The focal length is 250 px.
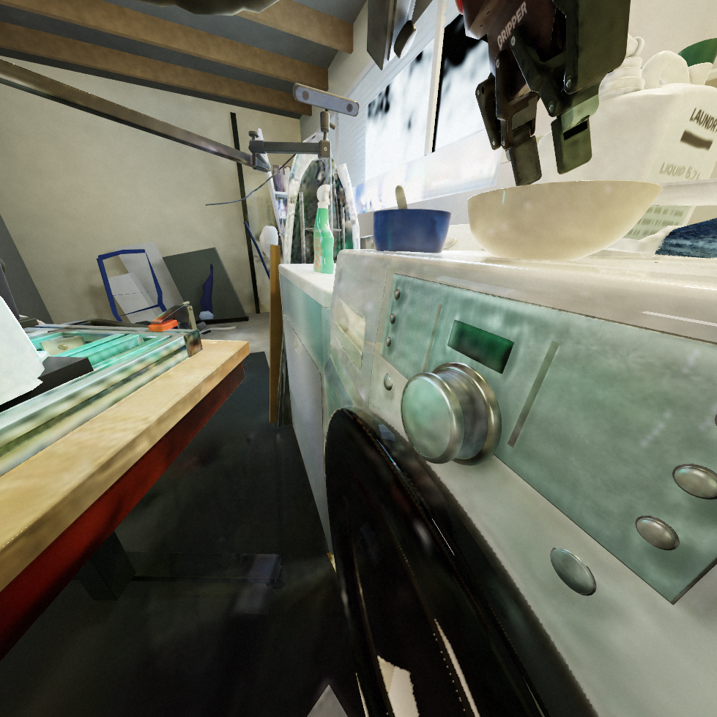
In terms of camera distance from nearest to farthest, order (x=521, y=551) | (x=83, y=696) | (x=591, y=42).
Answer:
(x=521, y=551)
(x=591, y=42)
(x=83, y=696)

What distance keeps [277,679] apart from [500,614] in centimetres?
94.6

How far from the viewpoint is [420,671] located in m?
0.217

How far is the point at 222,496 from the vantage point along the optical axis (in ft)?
3.723

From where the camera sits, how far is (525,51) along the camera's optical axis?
0.175 meters

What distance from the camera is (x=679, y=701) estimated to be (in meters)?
0.076

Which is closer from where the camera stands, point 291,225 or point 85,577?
point 85,577

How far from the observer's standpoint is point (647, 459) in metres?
0.078

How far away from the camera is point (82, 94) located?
435 mm

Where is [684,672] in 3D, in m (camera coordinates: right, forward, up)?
(0.097, 0.075, -0.093)

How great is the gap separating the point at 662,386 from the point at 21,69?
0.798 metres

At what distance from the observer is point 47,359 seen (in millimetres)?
297

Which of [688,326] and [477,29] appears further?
[477,29]

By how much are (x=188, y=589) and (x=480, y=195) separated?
4.150 feet

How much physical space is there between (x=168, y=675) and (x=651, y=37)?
2.096 metres

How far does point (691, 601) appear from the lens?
7.2cm

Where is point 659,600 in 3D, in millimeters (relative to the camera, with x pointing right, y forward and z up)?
(93, 78, -75)

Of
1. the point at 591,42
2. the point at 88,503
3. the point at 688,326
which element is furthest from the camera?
the point at 88,503

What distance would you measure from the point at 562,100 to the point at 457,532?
0.948 feet

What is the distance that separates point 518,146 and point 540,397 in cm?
26.6

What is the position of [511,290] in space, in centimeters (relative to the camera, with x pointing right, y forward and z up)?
(7.2, 11.8, 3.2)

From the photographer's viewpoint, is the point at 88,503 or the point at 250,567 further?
the point at 250,567

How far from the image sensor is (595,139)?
0.334 metres
